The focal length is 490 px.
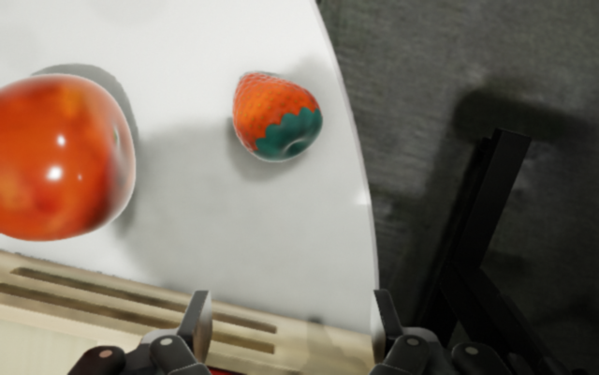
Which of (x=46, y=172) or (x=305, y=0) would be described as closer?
(x=46, y=172)

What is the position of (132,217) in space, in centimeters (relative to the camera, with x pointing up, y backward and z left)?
(-1.8, -28.7, 9.7)

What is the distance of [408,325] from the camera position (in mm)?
1127

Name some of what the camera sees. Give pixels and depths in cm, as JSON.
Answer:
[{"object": "strawberry", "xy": [296, 120], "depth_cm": 23.1}]

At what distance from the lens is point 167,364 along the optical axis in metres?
0.154

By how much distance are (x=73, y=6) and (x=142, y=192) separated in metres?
0.104

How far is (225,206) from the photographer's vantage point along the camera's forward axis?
284mm

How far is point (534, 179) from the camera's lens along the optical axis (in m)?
1.034

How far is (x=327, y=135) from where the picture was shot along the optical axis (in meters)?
0.272

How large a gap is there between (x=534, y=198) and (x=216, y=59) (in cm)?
95.6

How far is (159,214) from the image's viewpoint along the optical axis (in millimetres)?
286

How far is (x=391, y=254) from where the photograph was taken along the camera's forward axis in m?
1.082

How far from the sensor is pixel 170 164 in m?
0.278

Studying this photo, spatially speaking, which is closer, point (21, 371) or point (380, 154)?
point (21, 371)

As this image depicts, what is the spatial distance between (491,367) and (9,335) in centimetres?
28.2

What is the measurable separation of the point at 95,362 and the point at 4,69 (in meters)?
0.188

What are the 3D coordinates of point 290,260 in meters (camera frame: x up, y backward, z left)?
(-0.043, -0.292, 0.005)

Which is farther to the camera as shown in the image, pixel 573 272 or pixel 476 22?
pixel 573 272
